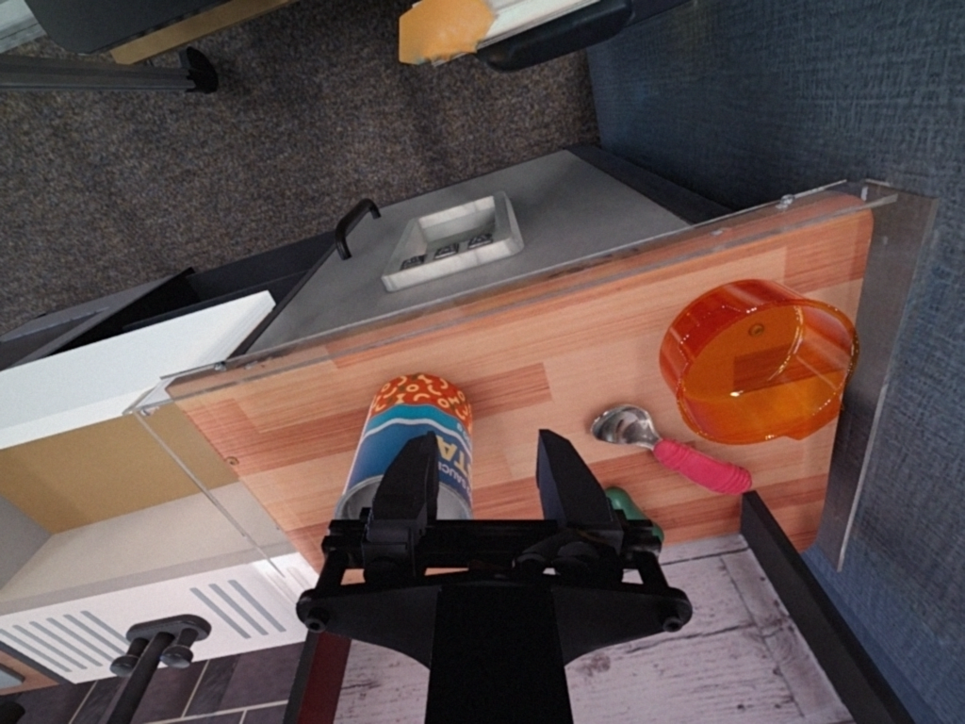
Prompt: How far does the hand need to go straight ahead to be even with the spoon at <693, 468>? [millimetres] Number only.
Response: 87

Prompt: How far does the hand need to go straight ahead to be even with the orange clear bowl at <740, 362>? [millimetres] Number only.
Response: 91

Prompt: How far does the hand need to go straight ahead to be even with the surface at <932, 36>? [millimetres] Number only.
Response: 95

Prompt: How far does the hand need to go straight ahead to be even with the surface at <239, 610>? [millimetres] Number only.
Response: 118

